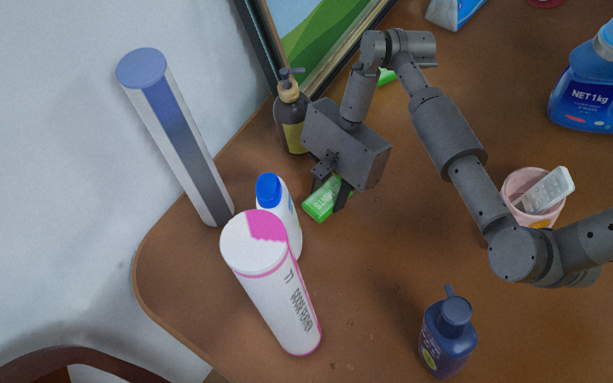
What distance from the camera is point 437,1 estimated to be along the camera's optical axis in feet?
3.863

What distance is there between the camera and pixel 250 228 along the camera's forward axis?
1.924 ft

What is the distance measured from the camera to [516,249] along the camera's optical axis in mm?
570

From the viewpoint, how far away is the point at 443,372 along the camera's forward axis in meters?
0.797

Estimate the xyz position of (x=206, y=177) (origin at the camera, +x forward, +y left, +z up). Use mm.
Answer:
(909, 165, 22)

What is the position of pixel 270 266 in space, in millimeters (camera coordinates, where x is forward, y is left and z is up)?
(567, 37, -77)

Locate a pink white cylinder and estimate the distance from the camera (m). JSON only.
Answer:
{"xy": [297, 320], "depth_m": 0.745}

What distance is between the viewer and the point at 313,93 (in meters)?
1.136

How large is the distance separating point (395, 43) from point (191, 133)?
321 millimetres

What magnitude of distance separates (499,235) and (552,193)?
0.347 meters

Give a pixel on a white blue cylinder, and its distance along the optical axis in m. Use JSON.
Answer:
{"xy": [168, 121], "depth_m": 0.768}

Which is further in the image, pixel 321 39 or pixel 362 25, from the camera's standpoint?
pixel 362 25

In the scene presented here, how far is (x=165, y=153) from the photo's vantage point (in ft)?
2.748

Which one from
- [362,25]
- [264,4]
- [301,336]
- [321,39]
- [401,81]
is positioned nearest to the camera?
[401,81]

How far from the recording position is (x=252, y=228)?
58.7 cm

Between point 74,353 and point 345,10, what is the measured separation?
82.4 cm

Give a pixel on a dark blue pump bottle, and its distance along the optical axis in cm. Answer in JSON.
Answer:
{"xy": [434, 356], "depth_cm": 77.1}

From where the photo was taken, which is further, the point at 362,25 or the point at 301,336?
the point at 362,25

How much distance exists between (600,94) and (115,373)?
0.950 meters

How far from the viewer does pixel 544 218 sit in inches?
34.21
